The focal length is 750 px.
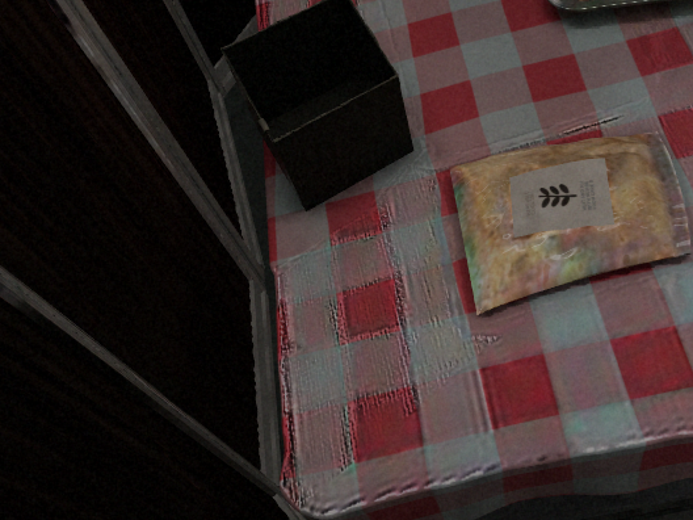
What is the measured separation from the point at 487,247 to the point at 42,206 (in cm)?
42.1

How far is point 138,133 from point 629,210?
0.668m

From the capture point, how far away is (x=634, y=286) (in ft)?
1.580

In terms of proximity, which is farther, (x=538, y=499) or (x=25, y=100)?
(x=538, y=499)

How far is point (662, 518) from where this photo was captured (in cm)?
101.6

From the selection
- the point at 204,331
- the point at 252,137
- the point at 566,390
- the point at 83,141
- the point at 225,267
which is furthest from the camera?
the point at 252,137

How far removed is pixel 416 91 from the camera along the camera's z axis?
2.011 ft

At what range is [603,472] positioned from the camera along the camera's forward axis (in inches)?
18.49

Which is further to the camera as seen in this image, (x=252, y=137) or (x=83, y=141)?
(x=252, y=137)

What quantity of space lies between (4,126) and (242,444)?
57.2 cm

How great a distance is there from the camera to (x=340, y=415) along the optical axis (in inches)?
19.17

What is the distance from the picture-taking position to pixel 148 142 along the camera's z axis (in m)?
0.993

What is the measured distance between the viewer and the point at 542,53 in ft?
1.971

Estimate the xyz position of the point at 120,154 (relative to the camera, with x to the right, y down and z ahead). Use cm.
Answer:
(-26.6, -12.4, 89.2)

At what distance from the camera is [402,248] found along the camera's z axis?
54.0cm

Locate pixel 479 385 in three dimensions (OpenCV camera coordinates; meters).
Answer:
(0.084, 0.079, 0.474)

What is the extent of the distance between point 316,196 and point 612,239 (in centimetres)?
21.5

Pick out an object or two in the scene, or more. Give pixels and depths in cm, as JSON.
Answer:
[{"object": "black open box", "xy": [314, 125], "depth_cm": 51.0}]
